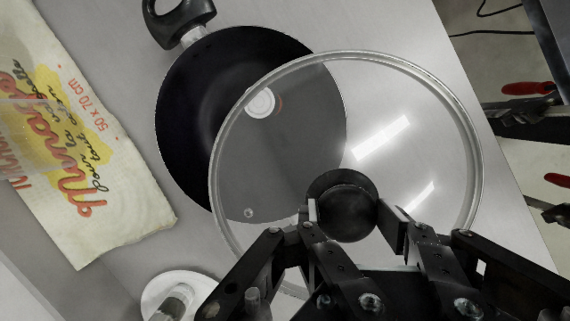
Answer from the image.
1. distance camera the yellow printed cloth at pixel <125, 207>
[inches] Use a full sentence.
The photo places the yellow printed cloth at pixel <125, 207> at a depth of 16.5 inches.
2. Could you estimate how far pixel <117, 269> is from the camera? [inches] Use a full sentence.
In this image, the depth of pixel <117, 269> is roughly 18.3 inches.
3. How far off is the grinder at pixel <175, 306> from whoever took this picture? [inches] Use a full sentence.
The scene depth at the grinder at pixel <175, 306> is 15.8 inches.
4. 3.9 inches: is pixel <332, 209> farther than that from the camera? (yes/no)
Yes
